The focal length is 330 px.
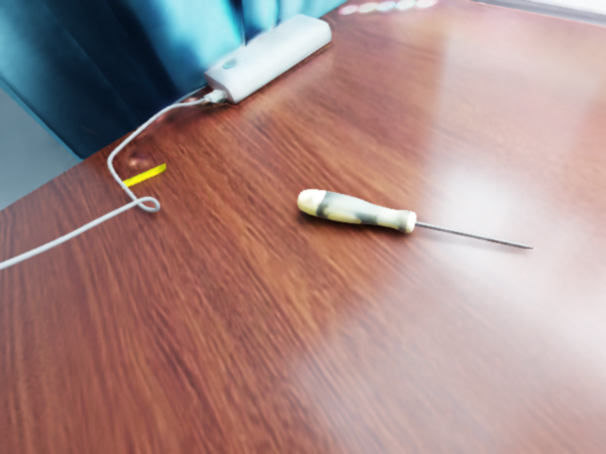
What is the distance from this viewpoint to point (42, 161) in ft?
2.498

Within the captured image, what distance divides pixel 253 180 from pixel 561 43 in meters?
0.315

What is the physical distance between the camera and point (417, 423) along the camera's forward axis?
16.9 cm

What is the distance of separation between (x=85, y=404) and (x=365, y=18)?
494mm

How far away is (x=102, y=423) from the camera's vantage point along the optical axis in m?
0.208

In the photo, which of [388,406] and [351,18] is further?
[351,18]

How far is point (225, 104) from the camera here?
390 millimetres

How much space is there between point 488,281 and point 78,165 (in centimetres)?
43.6

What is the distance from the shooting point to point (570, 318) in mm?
179

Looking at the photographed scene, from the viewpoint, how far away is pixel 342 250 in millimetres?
238

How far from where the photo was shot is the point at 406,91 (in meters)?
0.323

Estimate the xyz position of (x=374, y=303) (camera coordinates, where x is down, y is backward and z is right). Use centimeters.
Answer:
(4.8, -21.0, 4.5)

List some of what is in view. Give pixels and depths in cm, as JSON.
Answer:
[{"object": "white power bank", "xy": [285, 52], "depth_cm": 38.1}, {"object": "yellow strip", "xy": [159, 167], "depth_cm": 34.5}]

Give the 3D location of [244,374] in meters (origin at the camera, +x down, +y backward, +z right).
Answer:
(0.091, -0.204, -0.036)

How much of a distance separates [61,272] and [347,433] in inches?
10.86

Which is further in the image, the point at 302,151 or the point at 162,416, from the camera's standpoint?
the point at 302,151

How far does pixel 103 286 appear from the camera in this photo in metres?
0.273

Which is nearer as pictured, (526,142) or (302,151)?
(526,142)
